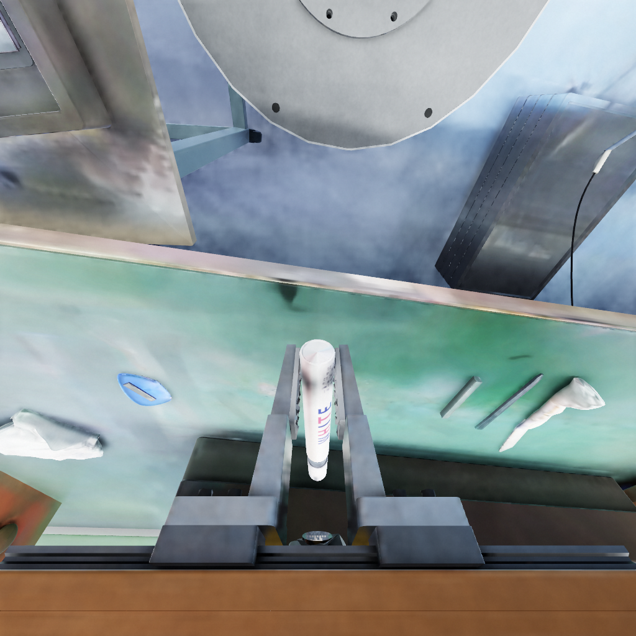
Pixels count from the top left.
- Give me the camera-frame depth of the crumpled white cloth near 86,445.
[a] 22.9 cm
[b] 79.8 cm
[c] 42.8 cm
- [a]
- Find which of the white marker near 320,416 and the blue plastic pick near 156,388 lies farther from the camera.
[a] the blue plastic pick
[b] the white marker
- [a]
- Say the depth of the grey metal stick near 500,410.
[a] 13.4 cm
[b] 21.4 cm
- [b]
